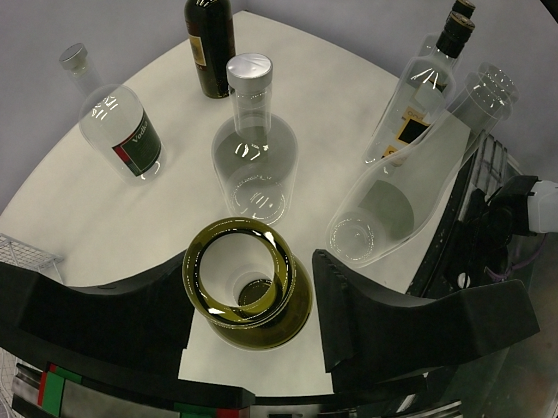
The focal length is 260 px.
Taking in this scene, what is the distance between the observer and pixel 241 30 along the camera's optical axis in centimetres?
57.0

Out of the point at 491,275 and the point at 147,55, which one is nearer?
the point at 491,275

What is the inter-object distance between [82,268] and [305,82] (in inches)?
21.06

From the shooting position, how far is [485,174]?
1.412 feet

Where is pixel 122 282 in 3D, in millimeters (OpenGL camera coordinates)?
(-55, -26, -78)

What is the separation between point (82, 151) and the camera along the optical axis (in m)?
0.41

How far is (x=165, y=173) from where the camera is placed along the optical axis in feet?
1.31

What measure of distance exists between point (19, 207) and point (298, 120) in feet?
2.01

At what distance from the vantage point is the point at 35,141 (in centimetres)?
37.3

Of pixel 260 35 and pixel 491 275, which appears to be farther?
pixel 260 35

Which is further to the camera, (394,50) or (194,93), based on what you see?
(394,50)

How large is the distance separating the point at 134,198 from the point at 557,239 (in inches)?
36.10

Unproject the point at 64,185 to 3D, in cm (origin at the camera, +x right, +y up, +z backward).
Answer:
(-41.3, 4.4, -38.4)

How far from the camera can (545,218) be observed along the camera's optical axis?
20.6 centimetres

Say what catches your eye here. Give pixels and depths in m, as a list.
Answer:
- wire wine rack (61,258): 0.323 m
- open clear bottle (363,226): 0.229 m

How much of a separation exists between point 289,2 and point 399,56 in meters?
0.33

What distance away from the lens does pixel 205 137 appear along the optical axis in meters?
0.43

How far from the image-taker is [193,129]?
434mm
